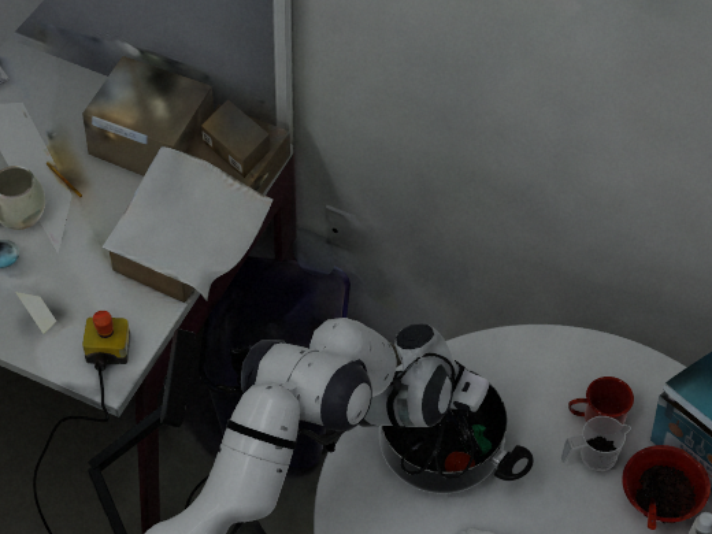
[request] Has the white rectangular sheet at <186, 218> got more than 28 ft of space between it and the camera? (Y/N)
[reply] N.
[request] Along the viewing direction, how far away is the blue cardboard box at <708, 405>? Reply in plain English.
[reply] The blue cardboard box at <708, 405> appears at a camera distance of 10.8 ft.
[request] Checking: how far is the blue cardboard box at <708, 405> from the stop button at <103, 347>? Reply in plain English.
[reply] The real-world distance between the blue cardboard box at <708, 405> and the stop button at <103, 347> is approximately 3.9 ft.
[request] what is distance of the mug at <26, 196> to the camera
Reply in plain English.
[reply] Measured from the camera, the mug at <26, 196> is 12.0 ft away.
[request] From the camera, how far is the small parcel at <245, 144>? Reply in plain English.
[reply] The small parcel at <245, 144> appears at a camera distance of 12.2 ft.
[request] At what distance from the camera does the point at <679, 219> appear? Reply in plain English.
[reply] The point at <679, 219> sits 11.7 ft from the camera.
